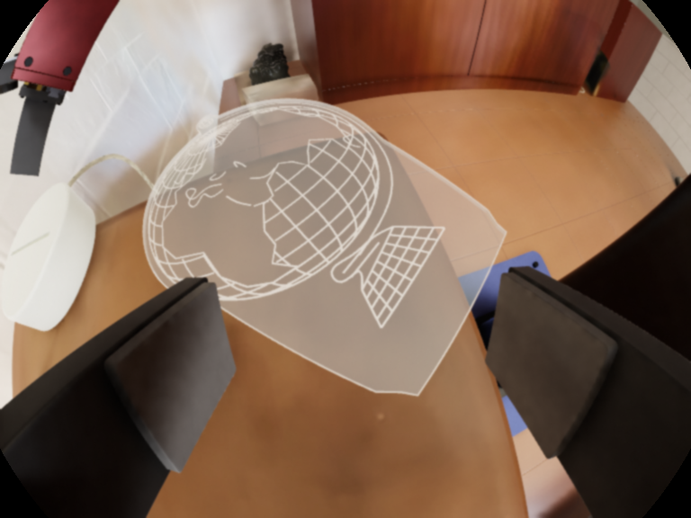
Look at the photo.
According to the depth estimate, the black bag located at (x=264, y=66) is 88.0 centimeters from the camera.
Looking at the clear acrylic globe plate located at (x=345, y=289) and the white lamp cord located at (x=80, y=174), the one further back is the white lamp cord.
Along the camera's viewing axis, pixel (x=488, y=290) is 60.3 centimeters out.
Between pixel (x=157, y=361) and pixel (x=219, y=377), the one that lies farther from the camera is pixel (x=219, y=377).
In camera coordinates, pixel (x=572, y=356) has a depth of 3.2 centimeters.
